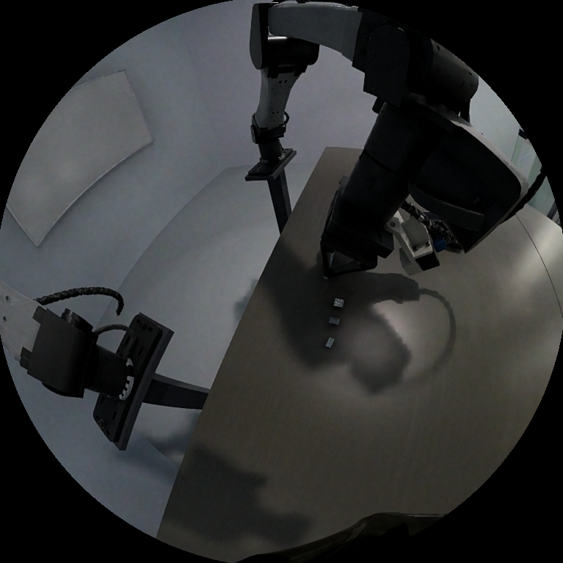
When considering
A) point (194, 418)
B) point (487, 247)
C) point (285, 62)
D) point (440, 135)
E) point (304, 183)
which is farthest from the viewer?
point (304, 183)

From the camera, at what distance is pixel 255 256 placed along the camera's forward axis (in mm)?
1371

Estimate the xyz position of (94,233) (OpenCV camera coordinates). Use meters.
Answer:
(-1.657, -0.424, 1.146)

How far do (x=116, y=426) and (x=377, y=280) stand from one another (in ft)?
1.361

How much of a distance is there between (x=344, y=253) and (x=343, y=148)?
0.602m

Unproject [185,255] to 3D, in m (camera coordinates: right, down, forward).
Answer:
(-0.819, -0.219, 1.534)

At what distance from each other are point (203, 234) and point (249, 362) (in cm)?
167.6

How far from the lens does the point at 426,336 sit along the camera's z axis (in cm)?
18.7

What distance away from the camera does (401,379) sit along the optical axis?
0.168 m

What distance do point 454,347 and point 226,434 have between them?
0.289 metres

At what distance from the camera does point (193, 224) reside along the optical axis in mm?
1810

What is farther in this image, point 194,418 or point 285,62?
point 194,418

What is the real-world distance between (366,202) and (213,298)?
3.941 ft

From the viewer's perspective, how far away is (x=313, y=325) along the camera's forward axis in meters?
0.226

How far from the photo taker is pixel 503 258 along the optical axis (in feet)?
0.696

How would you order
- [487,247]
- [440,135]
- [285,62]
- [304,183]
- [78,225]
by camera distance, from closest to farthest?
[440,135] → [285,62] → [487,247] → [78,225] → [304,183]

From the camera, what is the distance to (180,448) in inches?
26.89

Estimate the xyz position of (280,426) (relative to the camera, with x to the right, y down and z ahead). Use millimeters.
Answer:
(-1, 150, 165)

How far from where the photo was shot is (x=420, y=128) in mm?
80

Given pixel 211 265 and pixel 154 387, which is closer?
pixel 154 387

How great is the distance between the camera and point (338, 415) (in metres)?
0.162

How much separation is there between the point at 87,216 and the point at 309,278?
195.3 centimetres

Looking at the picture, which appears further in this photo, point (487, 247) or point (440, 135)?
point (487, 247)
